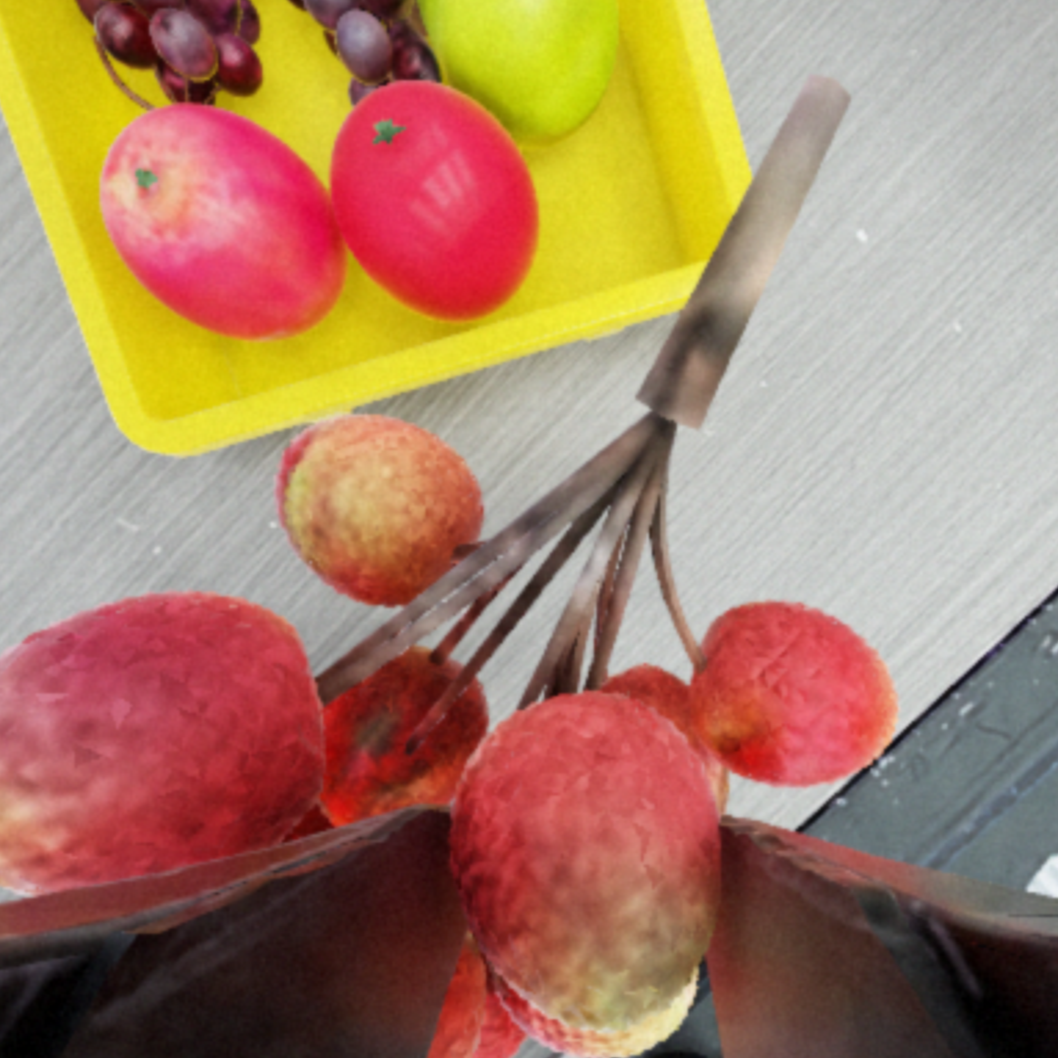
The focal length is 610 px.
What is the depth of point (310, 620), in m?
0.294
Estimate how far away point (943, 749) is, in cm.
30.6
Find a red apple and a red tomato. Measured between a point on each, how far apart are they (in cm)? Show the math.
Red apple: pixel (219, 183), depth: about 20.4 cm
Red tomato: pixel (443, 236), depth: about 21.4 cm
Gap in the image plane: about 7.3 cm
Depth gap = 21.4 - 20.4 = 1.0 cm
Straight-line distance = sqrt(gap in the image plane^2 + depth gap^2) = sqrt(7.3^2 + 1.0^2) = 7.4 cm
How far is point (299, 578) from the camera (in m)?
0.293
